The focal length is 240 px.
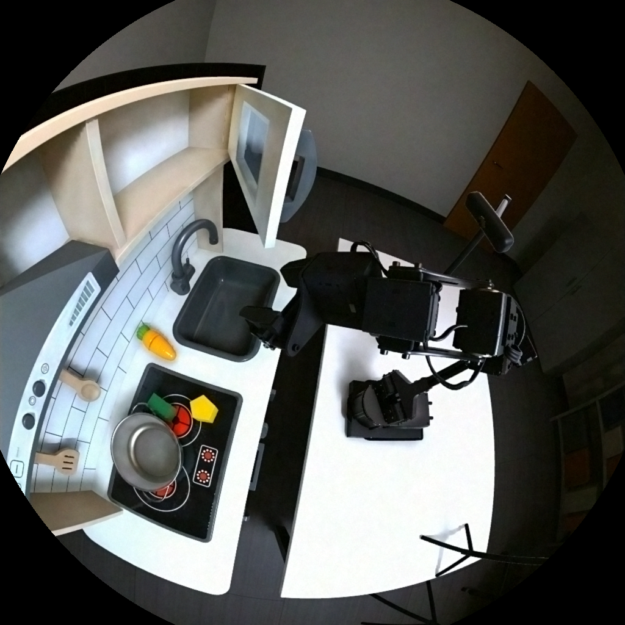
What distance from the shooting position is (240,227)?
1425 mm

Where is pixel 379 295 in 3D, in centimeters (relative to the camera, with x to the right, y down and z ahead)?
(3.3, -0.8, 11.1)

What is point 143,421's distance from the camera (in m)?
0.278

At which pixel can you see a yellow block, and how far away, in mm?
(202, 403), 309 mm

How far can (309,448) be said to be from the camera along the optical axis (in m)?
0.449

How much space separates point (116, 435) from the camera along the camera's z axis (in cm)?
23.2

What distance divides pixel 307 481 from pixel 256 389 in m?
0.239

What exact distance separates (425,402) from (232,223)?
147.9 cm

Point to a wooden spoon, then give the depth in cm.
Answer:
[90, 389], 20.5 cm

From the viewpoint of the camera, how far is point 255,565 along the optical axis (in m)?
0.489

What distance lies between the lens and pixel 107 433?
0.258 meters

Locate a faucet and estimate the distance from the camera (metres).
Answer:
(182, 237), 0.362 metres

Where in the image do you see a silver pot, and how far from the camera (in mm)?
(141,454), 261 mm

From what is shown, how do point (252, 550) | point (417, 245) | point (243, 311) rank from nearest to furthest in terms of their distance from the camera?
point (243, 311) < point (252, 550) < point (417, 245)

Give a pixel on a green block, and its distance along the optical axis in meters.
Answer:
[169, 410], 0.292 meters

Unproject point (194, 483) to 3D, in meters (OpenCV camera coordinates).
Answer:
(-0.184, 0.265, 0.265)

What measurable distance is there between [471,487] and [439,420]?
260 mm

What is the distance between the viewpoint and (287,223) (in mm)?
1562

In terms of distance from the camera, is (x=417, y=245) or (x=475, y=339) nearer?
(x=475, y=339)

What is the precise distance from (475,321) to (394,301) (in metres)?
0.050

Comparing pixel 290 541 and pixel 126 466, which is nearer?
pixel 126 466

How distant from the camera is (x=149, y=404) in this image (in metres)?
0.283

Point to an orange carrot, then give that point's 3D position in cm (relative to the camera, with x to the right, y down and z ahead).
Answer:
(164, 350), at (-25.6, 6.5, 34.8)
